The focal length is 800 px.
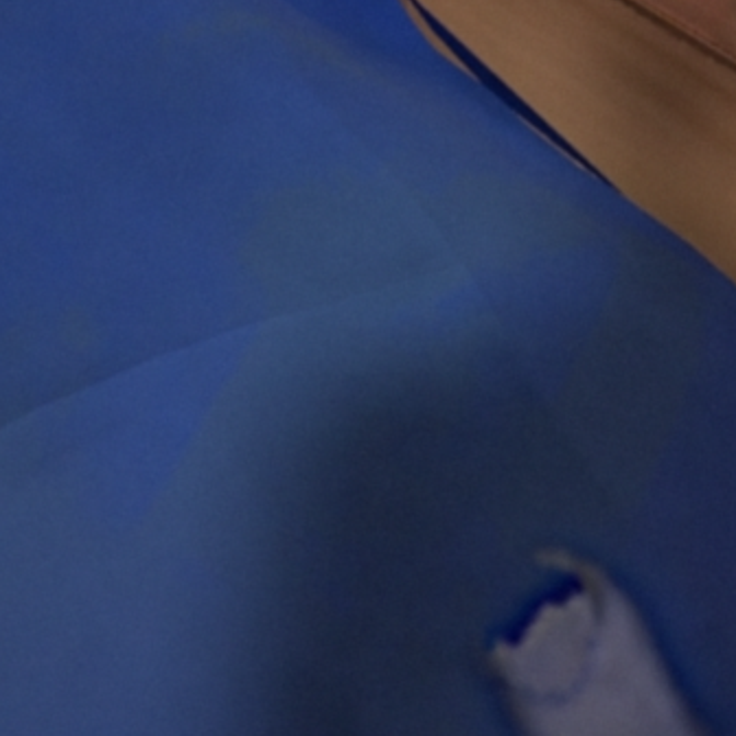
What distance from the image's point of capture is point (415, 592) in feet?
0.345

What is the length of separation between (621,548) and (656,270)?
0.242 ft

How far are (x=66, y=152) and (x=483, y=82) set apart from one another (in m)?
0.149

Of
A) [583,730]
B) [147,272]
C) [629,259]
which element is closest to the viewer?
[583,730]

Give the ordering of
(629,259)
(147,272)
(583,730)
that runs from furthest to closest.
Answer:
(629,259) > (147,272) > (583,730)

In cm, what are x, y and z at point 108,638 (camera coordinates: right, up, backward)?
(-3.0, -3.2, -10.1)

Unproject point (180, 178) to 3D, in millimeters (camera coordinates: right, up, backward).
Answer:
(-34, 35, -147)

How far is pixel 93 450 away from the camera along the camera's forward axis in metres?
0.113

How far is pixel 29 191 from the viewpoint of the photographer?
0.133m

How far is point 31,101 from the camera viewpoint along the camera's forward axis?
139 mm

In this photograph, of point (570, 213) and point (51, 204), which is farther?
point (570, 213)

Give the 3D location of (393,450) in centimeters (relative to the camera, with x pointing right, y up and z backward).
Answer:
(0.4, -1.1, -11.5)

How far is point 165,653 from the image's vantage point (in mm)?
100

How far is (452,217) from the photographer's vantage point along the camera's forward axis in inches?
5.79

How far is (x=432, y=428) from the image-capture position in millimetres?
119

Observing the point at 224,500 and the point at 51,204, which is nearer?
the point at 224,500

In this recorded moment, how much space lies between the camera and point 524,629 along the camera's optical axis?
103mm

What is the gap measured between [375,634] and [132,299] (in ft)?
0.201

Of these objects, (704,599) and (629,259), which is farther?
(629,259)

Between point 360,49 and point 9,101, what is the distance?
0.130 m

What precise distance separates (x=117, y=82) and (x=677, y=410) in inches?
4.71

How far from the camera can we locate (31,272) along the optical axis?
0.126 meters
